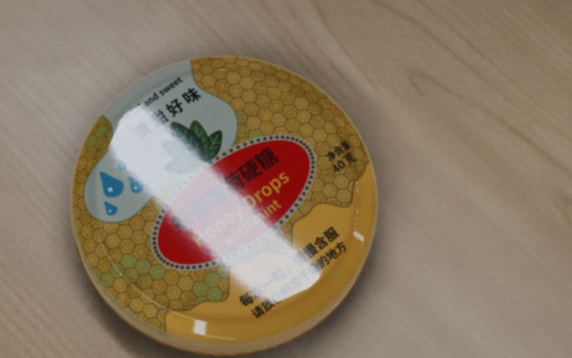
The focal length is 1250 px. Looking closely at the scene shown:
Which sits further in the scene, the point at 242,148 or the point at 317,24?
the point at 317,24

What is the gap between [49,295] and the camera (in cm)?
29.9

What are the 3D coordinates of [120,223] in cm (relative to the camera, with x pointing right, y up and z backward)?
(-3.8, -1.0, -28.4)

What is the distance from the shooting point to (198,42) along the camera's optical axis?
0.32m

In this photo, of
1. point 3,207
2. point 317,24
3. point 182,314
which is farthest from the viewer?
point 317,24

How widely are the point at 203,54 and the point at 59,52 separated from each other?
0.04 m

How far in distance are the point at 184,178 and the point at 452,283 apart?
0.07m

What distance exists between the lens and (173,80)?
297mm

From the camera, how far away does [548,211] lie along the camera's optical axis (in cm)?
31.5

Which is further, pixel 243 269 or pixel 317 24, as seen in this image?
pixel 317 24

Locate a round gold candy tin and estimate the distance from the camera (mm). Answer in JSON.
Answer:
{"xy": [235, 254], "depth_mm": 284}

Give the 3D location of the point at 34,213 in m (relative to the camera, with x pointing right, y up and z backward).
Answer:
(-0.061, -0.008, -0.306)

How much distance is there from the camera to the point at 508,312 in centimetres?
30.5

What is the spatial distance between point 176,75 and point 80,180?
0.03 metres

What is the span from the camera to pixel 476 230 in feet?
1.02

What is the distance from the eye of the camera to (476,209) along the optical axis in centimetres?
31.4

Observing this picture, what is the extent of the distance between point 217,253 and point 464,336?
0.07m

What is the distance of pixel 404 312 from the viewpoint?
0.995ft
